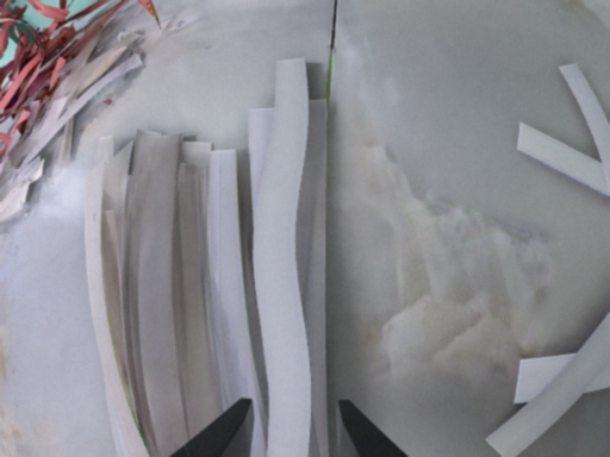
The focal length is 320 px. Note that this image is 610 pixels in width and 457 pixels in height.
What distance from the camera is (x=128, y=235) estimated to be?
0.154 m

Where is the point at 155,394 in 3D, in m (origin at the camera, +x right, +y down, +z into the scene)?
(-0.067, 0.075, 0.119)

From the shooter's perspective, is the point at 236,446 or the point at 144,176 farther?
the point at 144,176

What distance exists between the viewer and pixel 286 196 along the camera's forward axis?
138mm

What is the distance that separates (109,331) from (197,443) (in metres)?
0.089

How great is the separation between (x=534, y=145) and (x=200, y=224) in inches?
6.82

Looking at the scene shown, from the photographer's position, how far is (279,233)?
0.436ft

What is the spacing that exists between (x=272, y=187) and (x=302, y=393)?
0.289 feet

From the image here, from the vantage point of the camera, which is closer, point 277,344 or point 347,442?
point 347,442

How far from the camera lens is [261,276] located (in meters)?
0.129

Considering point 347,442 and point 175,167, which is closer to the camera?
point 347,442

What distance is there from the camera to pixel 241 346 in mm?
129

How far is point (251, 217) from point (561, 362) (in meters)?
0.161

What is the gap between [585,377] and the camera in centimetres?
9.2

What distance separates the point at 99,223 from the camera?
0.151m

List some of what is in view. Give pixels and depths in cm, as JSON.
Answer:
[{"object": "grey-beige strip", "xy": [195, 396], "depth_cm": 11.9}, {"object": "cream-white strip", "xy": [89, 199], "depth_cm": 16.3}, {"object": "white strip", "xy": [274, 201], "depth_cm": 13.8}, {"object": "greyish-taupe strip", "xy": [160, 327], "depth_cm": 12.8}, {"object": "greyish-white strip offcuts", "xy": [33, 110], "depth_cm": 22.2}]

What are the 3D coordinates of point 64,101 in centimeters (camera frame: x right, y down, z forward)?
(-20.8, -11.0, 20.5)

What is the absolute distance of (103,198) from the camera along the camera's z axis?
0.161 m
